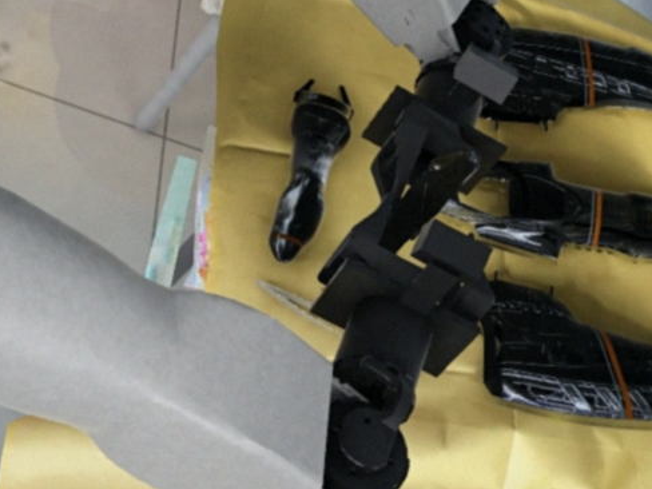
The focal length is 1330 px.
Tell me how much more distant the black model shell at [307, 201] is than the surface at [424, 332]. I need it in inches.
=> By about 12.2 inches.
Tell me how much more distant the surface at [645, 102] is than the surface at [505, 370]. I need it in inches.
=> By about 8.2 inches.
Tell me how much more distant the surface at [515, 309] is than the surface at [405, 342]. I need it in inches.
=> By about 13.8 inches.
